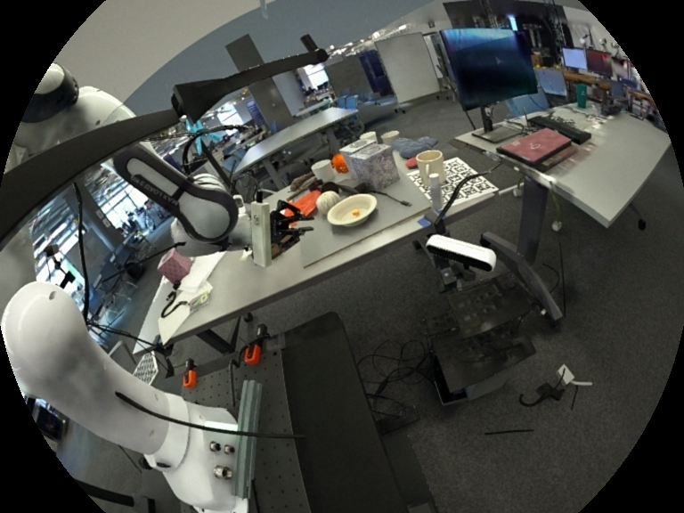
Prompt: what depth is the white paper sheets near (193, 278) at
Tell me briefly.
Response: The camera sees the white paper sheets near (193, 278) at a depth of 91.0 centimetres.

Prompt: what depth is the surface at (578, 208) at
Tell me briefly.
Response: The camera sees the surface at (578, 208) at a depth of 116.2 centimetres.

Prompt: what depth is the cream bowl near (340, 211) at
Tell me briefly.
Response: The camera sees the cream bowl near (340, 211) at a depth of 76.6 centimetres.

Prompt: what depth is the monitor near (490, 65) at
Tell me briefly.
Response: The camera sees the monitor near (490, 65) at a depth of 59.8 centimetres.

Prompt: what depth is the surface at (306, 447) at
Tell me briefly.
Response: The camera sees the surface at (306, 447) at a depth of 27.6 centimetres.

